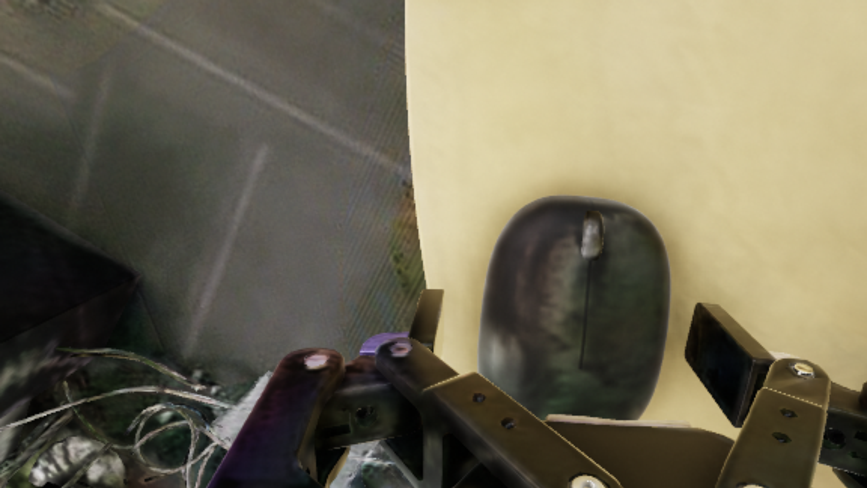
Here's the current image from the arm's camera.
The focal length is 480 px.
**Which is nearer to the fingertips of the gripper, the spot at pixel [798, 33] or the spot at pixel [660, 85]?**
The spot at pixel [660, 85].

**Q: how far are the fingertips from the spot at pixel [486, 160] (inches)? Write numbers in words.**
Two inches.

